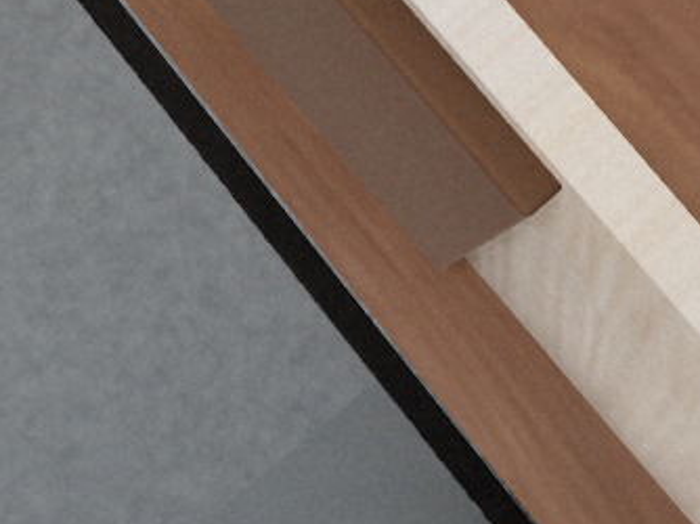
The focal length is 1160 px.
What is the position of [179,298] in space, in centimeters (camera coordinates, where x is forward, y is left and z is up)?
(108.0, 15.4, -3.2)

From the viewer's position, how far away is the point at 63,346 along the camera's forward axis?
1071 mm

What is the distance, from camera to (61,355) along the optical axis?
107.0 centimetres

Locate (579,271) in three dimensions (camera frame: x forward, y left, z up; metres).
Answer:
(0.263, -0.053, -0.002)

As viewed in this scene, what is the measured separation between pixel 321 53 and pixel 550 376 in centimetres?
13.7

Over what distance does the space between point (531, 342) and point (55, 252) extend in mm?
787

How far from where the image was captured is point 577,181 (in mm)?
224

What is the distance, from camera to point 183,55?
1.185 ft

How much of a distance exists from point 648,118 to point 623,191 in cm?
15.4

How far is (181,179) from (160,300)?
0.113 meters

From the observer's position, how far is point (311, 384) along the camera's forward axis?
1081 mm

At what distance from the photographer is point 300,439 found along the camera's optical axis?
1.076 meters

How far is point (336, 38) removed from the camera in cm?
25.5

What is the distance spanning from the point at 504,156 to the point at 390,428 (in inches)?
34.24

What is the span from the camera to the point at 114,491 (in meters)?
1.062

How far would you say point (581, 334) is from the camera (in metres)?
0.304

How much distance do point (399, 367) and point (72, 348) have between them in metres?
0.434

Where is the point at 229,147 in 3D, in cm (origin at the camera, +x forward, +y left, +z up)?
(74.3, 7.6, 7.3)
